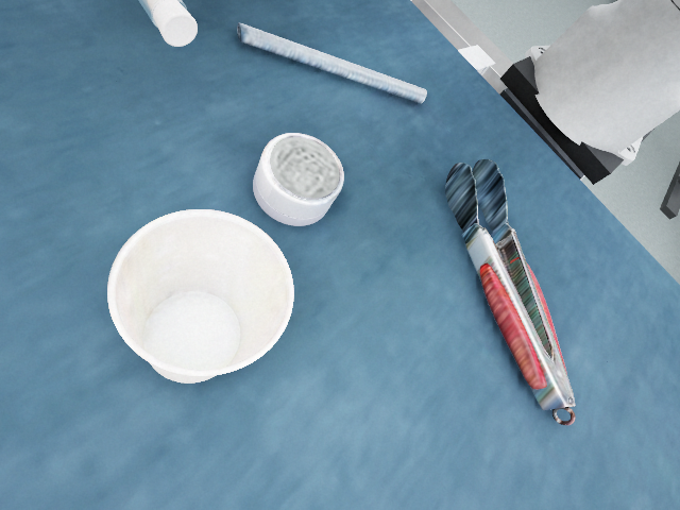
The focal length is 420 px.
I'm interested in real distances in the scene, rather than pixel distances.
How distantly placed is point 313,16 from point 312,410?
1.226 ft

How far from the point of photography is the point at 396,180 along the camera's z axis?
36.9cm

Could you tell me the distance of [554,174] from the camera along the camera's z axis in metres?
0.463

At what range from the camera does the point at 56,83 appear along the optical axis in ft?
0.943

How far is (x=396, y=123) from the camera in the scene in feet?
1.313

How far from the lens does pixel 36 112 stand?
0.274 metres

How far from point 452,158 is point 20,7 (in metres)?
0.363

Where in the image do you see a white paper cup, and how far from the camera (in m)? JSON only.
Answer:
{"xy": [224, 312], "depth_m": 0.259}

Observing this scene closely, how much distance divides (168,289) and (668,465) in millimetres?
422

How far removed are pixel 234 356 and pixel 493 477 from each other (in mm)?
195

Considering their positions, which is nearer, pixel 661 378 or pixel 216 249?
pixel 216 249

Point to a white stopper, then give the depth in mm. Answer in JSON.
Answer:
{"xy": [174, 34], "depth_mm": 239}

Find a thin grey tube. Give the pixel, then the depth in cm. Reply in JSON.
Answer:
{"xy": [389, 82], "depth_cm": 40.1}

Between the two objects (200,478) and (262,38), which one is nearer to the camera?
(200,478)

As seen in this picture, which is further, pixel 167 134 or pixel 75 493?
pixel 167 134

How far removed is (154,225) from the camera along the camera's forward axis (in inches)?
7.11

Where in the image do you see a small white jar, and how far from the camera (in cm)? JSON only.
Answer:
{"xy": [307, 179], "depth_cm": 29.1}

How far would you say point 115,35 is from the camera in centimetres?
32.2

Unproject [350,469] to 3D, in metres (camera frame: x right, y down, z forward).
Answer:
(0.006, 0.129, 0.253)

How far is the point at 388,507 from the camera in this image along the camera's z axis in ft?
0.825

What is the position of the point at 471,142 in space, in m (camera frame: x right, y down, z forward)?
(0.136, -0.116, 0.431)
